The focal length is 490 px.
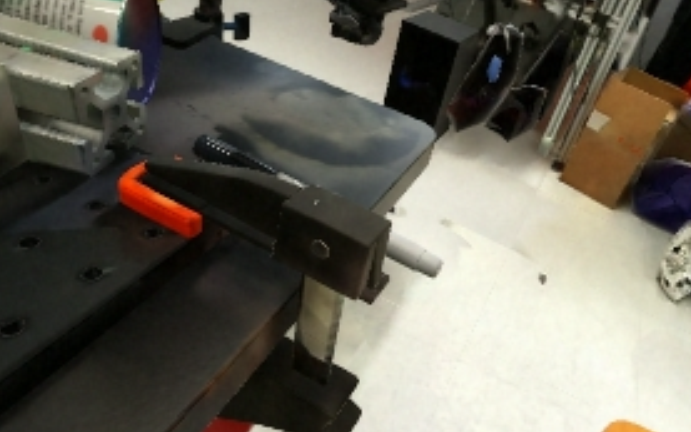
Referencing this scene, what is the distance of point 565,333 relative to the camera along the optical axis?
44.88 inches

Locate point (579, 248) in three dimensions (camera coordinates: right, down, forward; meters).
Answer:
(0.742, 0.104, 1.421)

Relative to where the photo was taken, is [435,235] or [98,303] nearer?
[98,303]

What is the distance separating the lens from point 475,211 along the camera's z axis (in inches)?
58.80

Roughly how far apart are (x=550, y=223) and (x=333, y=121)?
1.376 meters

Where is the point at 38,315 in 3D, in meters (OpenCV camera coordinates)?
(-0.086, 0.029, 0.163)

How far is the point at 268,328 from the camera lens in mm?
186

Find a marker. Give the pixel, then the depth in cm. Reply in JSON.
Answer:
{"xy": [397, 248], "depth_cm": 21.1}

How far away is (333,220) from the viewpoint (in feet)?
0.534

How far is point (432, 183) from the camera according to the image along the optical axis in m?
1.579

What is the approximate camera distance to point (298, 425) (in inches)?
9.01

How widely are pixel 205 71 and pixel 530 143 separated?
183.8cm

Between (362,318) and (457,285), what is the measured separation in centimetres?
27.7

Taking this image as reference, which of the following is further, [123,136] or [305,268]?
[123,136]

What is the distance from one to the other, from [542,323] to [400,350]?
389 mm

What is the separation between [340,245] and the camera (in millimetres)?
162

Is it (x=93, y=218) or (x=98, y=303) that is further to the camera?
(x=93, y=218)

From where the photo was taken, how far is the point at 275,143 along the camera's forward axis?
280mm
